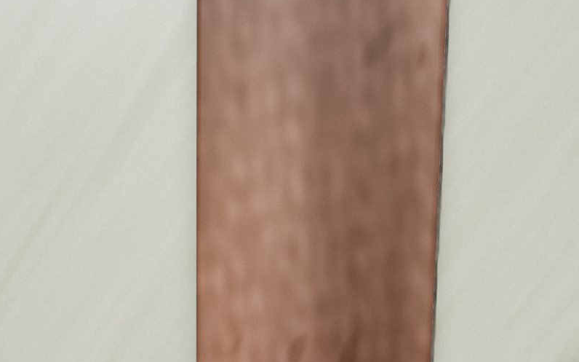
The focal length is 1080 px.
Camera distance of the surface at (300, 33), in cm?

17.3 cm

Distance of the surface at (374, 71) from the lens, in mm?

174 mm

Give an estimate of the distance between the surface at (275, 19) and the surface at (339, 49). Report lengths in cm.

1.1 cm

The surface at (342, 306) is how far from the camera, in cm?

18.0 cm

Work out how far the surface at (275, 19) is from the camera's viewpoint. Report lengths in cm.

17.3 cm

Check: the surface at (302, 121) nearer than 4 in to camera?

no

